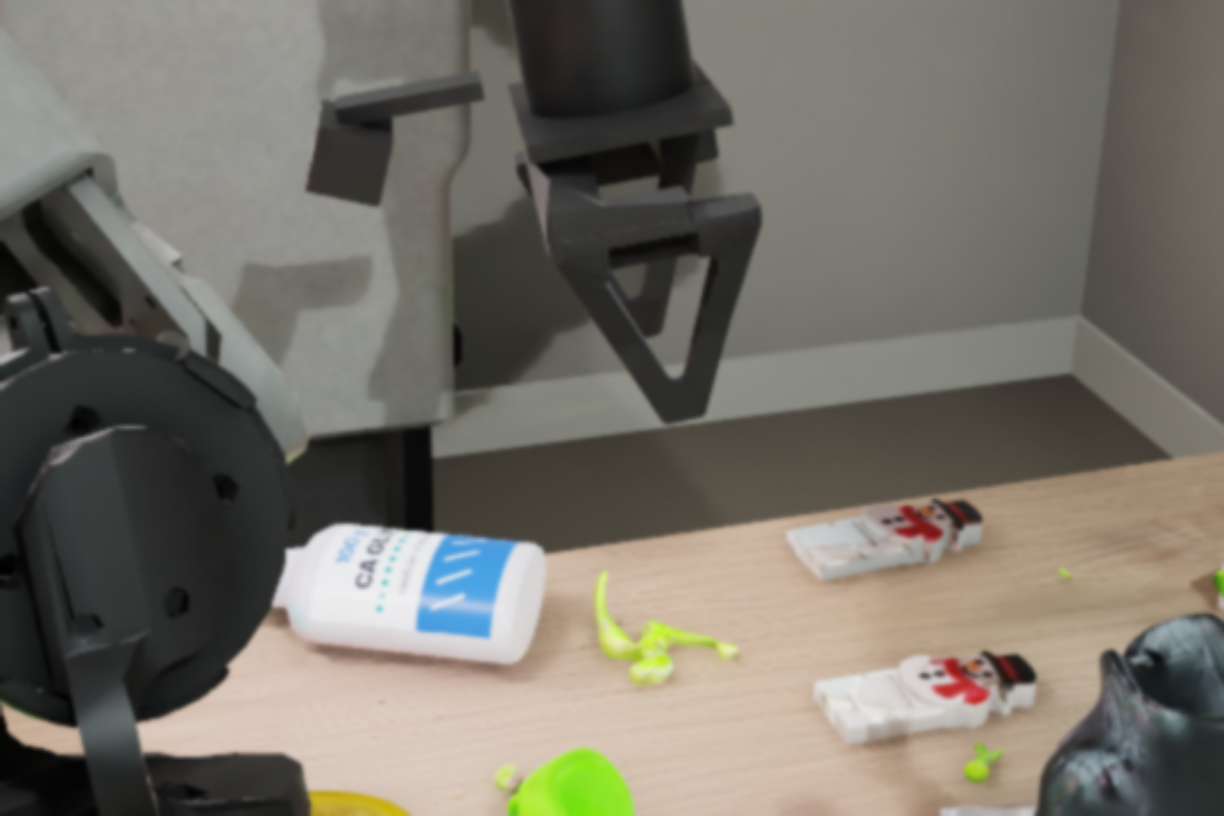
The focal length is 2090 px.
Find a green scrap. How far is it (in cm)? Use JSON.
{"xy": [656, 672], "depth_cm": 77.1}
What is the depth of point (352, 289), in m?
0.893
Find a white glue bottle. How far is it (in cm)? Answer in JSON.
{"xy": [336, 576], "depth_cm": 77.0}
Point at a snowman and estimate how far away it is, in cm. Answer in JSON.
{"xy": [835, 547], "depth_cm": 85.2}
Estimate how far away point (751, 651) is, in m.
0.796
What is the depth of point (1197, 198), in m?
2.501
